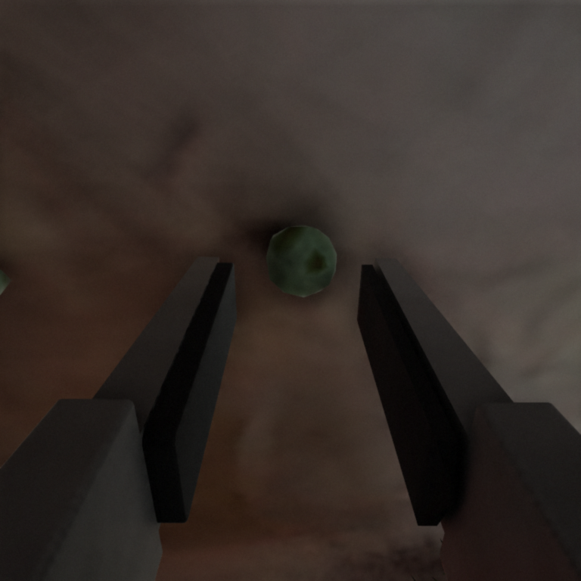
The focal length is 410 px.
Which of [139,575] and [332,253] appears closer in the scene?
[139,575]

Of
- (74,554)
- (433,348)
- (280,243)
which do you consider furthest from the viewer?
(280,243)

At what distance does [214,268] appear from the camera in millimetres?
75

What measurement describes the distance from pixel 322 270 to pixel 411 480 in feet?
0.125

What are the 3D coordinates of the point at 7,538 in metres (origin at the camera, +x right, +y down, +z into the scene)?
(-0.017, 0.015, 0.025)

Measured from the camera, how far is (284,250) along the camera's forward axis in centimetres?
7.2

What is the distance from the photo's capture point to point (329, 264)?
75 millimetres

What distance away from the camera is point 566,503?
2.7 cm

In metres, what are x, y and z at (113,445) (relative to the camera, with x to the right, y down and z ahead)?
(-0.014, 0.012, 0.032)

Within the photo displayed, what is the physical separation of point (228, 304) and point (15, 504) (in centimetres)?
4.7

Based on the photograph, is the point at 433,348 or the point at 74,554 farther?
the point at 433,348

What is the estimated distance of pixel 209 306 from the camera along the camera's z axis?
0.202ft

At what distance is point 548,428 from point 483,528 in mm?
10

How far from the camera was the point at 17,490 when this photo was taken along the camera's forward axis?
0.028 m

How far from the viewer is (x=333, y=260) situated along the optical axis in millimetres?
77

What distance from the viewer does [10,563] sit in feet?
0.076

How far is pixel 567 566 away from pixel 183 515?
0.110ft

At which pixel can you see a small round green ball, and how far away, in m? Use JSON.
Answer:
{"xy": [312, 271], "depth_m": 0.072}
